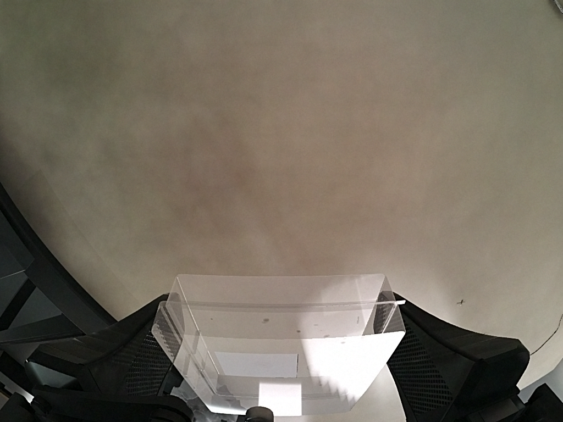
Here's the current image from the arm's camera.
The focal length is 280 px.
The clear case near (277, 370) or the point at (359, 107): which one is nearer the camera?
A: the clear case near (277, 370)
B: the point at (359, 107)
A
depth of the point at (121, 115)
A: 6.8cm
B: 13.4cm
B
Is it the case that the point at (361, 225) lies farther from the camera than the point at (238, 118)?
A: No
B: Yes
B
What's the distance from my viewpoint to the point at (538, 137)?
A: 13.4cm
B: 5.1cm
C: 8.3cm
A
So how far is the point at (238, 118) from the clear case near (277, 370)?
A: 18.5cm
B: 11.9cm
B
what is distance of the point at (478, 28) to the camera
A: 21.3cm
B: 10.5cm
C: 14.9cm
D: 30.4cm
B
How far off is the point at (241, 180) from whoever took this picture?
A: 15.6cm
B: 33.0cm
A
